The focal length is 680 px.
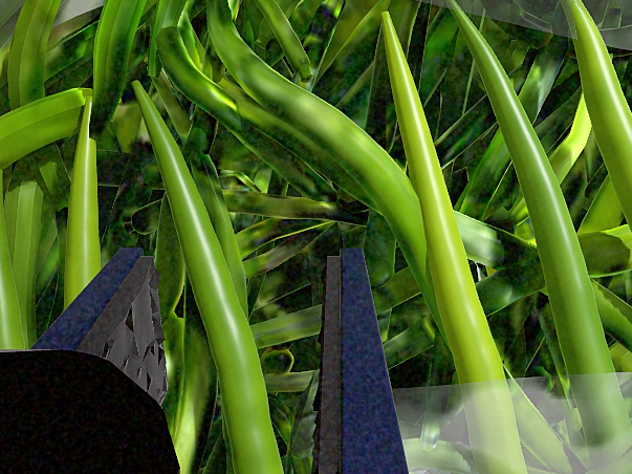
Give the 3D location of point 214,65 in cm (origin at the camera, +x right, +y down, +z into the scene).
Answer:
(-2.9, -4.9, 19.4)

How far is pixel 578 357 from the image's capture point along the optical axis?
173 mm

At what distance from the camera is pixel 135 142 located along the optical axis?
0.828 feet

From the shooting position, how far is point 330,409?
0.071m

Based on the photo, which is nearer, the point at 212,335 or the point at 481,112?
the point at 212,335

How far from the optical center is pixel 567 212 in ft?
0.581

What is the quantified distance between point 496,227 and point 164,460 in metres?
0.188

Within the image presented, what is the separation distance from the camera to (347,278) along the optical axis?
0.098 m

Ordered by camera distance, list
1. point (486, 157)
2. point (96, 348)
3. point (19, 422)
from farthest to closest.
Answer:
point (486, 157), point (96, 348), point (19, 422)

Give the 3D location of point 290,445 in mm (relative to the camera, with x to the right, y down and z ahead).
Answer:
(-7, 62, 202)

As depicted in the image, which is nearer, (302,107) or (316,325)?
(302,107)

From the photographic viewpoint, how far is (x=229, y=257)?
0.644 ft

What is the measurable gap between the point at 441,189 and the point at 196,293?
0.072 m

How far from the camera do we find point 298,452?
7.91 inches

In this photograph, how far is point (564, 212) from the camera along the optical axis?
17.6cm

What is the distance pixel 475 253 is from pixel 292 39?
7.8cm

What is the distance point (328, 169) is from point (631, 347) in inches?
3.72
